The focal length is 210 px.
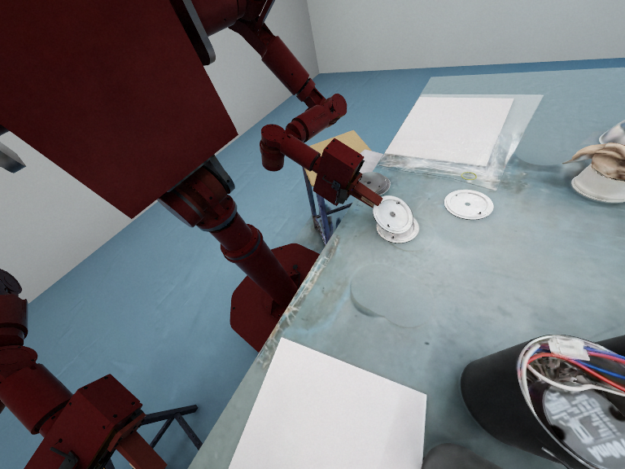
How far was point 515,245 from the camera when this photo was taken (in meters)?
0.405

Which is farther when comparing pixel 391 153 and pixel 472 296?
pixel 391 153

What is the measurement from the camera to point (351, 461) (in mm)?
284

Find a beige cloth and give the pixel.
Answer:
[608,155]

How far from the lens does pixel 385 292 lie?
0.409 meters

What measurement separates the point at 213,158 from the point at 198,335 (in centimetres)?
125.4

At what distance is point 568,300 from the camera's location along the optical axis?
1.101 feet

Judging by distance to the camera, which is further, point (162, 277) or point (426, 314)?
point (162, 277)

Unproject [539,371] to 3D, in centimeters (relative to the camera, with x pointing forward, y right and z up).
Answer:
(22.3, 24.0, -14.5)

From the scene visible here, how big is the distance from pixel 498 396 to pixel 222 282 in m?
1.569

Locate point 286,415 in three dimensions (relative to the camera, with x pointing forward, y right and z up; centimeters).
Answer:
(33.0, -4.1, -28.3)

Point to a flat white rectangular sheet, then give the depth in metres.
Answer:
(457, 130), 0.639 metres

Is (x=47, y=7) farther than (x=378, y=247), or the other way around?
(x=378, y=247)

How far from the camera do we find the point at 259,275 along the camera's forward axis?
787 mm

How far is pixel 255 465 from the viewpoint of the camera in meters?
0.304

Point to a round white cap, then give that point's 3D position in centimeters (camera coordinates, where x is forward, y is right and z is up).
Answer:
(458, 210), at (47.8, 33.1, 5.4)

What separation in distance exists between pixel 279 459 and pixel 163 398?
4.187 ft

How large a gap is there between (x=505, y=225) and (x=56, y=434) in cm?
80.2

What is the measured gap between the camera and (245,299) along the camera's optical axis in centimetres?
112.7

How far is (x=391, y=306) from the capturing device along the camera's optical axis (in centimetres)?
39.1
